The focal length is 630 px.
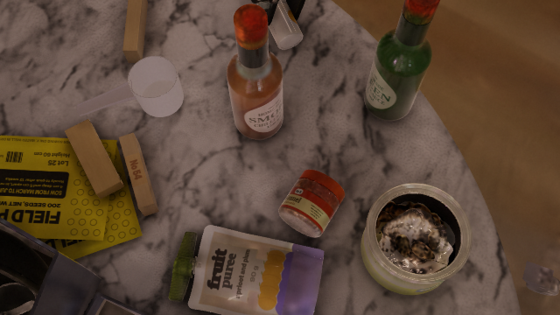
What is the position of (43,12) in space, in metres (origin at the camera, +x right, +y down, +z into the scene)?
(-0.256, -0.157, 0.681)

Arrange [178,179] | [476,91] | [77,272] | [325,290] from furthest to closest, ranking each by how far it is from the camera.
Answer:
[476,91] > [178,179] > [325,290] > [77,272]

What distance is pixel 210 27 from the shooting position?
2.207ft

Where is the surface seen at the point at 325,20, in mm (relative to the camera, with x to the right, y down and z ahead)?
(48, -147, 675)

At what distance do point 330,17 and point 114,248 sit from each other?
1.071ft

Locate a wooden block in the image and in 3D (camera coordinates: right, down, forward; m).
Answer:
(136, 22), at (-0.147, -0.138, 0.645)

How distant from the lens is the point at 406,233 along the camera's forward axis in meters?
0.548

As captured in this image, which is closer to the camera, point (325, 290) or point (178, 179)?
point (325, 290)

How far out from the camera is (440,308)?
0.562 meters

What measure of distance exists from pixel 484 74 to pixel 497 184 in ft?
0.900

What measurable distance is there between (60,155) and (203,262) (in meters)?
0.181

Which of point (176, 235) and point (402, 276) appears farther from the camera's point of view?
point (176, 235)

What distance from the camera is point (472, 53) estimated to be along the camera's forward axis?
4.971ft

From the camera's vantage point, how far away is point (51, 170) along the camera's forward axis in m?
0.609

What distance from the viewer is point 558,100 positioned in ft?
4.815

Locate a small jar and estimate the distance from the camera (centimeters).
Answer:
(307, 198), 55.2 centimeters

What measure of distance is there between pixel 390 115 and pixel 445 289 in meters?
0.172

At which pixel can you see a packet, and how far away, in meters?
[251,259], 0.553 meters

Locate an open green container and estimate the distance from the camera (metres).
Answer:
[411, 213], 0.547 metres

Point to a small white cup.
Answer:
(164, 96)

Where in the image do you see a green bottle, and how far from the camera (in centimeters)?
(388, 100), 58.8 centimeters

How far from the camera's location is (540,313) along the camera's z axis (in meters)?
1.288

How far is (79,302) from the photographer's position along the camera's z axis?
53.3cm
